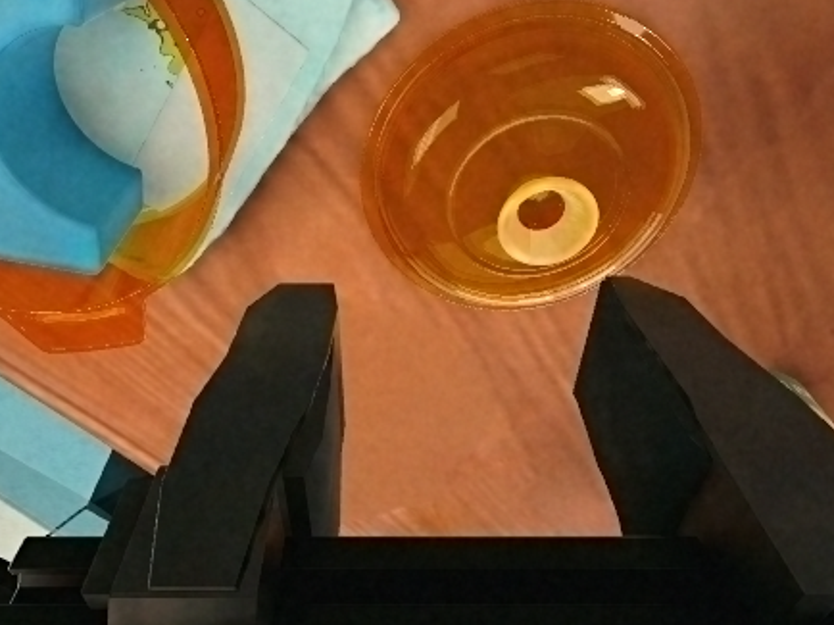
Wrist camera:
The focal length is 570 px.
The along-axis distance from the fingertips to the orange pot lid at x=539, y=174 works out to 5.3 cm.
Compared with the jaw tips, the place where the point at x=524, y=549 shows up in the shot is lower.
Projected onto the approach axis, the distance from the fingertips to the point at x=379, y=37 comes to 6.5 cm.
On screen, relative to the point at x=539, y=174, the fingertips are lower.
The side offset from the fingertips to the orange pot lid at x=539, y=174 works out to 2.4 cm to the right.
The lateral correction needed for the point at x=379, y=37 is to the left.
